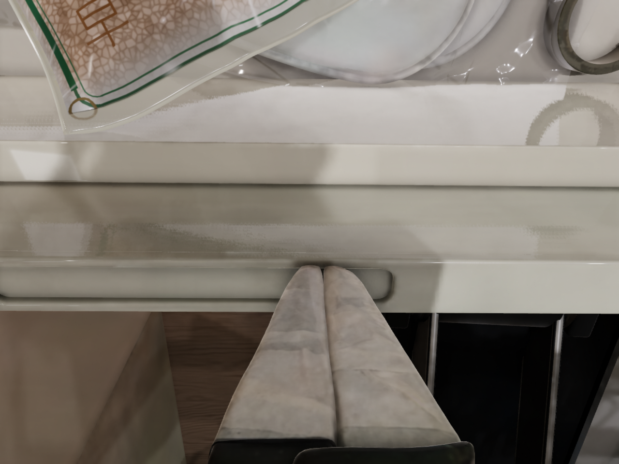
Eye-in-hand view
- How far is the spot at pixel (169,73) displaced vertically from the end effector's aim, in the end effector frame?
- up by 5.1 cm
- Should the arm shift up or down, in the image from its camera, to be aimed at the spot at pixel (604,185)?
- up
- Where along the depth axis is the spot at pixel (561,187), counting from the camera?
- ~17.8 cm
- Estimate the left/right move needed to align the gripper with the spot at pixel (169,73).
- left by 6.0 cm
- Report the distance the spot at pixel (604,185) lies ahead of the fingertips along the gripper's heading.
- ~5.6 cm
- how far do I still have to push forward to be even with the spot at pixel (169,73)
- ~8.3 cm
- From the jaws, how far left or right is the spot at pixel (604,185)?
- right by 11.0 cm
